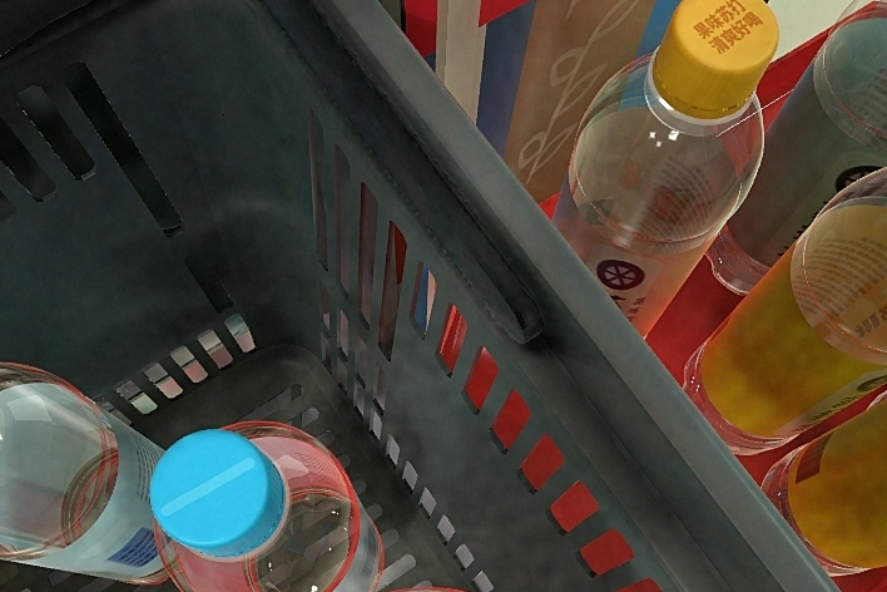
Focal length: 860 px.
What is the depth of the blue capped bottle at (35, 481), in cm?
27.6
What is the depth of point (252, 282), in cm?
37.4
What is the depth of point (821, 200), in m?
0.342
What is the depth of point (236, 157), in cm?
30.3
